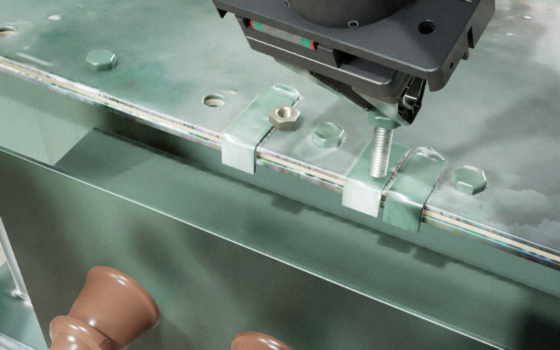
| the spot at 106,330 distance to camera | 0.498 metres |
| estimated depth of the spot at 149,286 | 0.509 metres |
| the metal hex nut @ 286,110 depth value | 0.437 metres |
